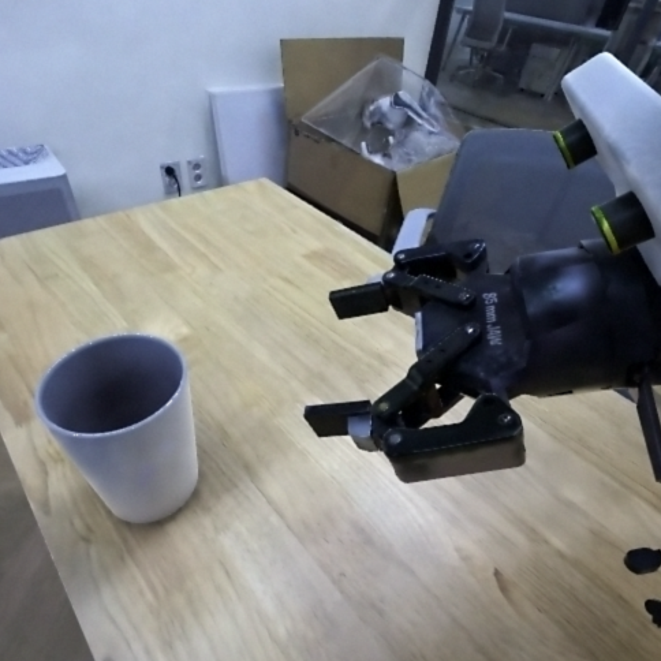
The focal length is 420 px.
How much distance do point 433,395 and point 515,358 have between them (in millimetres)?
42

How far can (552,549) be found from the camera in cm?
33.4

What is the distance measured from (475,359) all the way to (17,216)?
133.7 centimetres

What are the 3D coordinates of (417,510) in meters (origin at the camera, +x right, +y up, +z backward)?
(0.073, -0.150, -0.350)

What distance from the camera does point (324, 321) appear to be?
519 mm

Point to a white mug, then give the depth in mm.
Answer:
(150, 466), 274 mm

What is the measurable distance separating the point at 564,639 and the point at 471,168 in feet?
2.30

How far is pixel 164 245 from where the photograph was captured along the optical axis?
616 mm

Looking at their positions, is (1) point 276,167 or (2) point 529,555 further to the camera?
(1) point 276,167

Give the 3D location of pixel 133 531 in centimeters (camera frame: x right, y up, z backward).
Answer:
(-14.7, -15.1, -32.3)

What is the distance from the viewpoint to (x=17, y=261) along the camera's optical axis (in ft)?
1.83

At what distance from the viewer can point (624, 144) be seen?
0.432ft

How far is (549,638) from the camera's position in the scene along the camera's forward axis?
28.8 cm

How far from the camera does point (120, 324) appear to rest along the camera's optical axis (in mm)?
487

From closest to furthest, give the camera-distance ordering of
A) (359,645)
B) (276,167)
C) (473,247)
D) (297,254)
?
(473,247)
(359,645)
(297,254)
(276,167)

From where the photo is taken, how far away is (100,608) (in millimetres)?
286

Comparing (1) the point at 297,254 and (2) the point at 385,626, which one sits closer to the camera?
(2) the point at 385,626

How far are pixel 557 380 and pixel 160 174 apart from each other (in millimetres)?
1768
